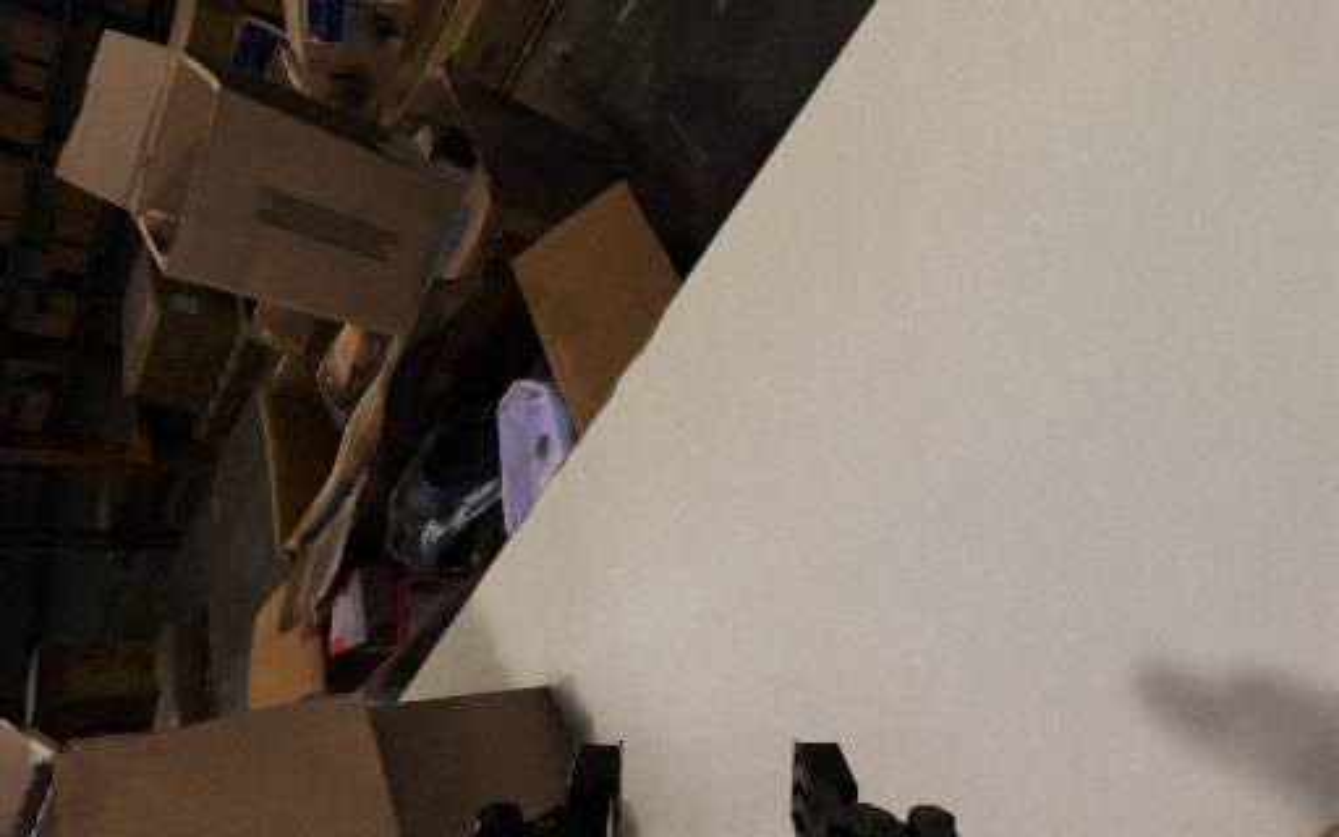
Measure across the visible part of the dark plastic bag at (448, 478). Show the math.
Physical size ~ 14.0 cm
Opposite edges: (418, 448), (481, 511)
Apparent size = sqrt((481 - 418)**2 + (511 - 448)**2) = 89 px
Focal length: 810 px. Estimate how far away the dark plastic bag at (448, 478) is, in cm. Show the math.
Distance = focal length * physical size / apparent size = 810 * 14.0 / 89 = 127.4 cm
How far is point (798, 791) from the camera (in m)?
0.157
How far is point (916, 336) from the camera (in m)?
0.385
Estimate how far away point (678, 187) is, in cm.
153.6
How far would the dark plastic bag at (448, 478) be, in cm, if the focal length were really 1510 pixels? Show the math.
Distance = focal length * physical size / apparent size = 1510 * 14.0 / 89 = 237.5 cm
